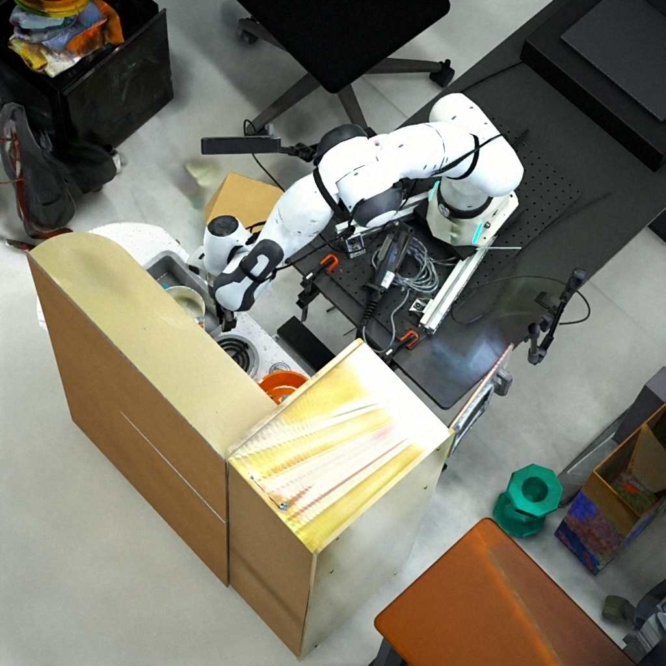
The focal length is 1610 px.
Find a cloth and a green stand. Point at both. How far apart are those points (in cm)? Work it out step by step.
Cloth: pixel (41, 22), depth ≈ 414.2 cm
Green stand: pixel (529, 501), depth ≈ 406.9 cm
Offset across the image ≈ 174.9 cm
Depth offset = 414.2 - 406.9 = 7.3 cm
Total distance = √(offset across the image² + depth offset²) = √(174.9² + 7.3²) = 175.1 cm
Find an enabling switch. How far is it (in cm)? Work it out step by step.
Pixel: (397, 242)
Edge pixels: (359, 323), (406, 223)
Size in pixels = √((406 - 359)² + (323 - 223)²) = 110 px
Physical size ≈ 25.6 cm
Depth = focal length × physical size / size in pixels = 1610 × 25.6 / 110 = 374.7 cm
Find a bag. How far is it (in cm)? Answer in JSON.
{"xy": [95, 168], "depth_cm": 438.0}
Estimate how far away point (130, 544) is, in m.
4.183
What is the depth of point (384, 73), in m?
4.803
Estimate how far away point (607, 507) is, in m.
3.853
